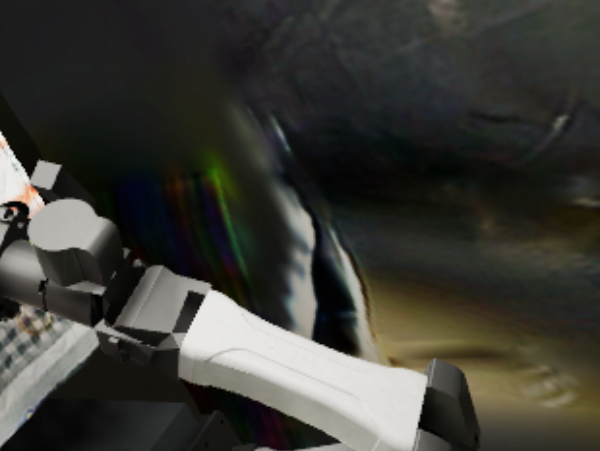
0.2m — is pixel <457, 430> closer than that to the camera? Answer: No.
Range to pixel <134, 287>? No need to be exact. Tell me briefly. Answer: I'd estimate 0.58m.
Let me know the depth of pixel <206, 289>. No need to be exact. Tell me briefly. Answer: I'd estimate 0.55m.
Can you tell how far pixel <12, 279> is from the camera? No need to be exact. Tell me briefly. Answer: Close to 0.56m.
